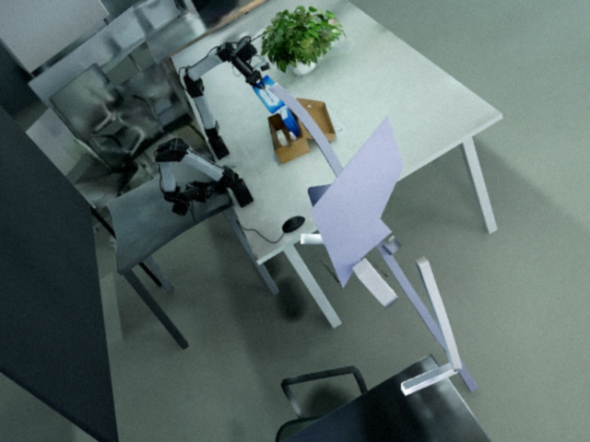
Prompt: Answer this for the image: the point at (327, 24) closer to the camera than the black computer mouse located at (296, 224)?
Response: no

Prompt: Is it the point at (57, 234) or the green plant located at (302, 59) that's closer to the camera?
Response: the point at (57, 234)

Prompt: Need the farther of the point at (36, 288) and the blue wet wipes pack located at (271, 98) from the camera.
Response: the blue wet wipes pack located at (271, 98)

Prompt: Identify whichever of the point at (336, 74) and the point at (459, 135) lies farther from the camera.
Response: the point at (336, 74)

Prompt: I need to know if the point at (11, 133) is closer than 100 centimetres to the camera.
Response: no

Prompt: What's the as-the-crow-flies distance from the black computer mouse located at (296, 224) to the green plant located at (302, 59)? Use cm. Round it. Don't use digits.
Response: one hundred ten centimetres

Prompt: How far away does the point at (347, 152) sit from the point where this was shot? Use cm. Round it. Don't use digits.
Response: two hundred seventy-two centimetres

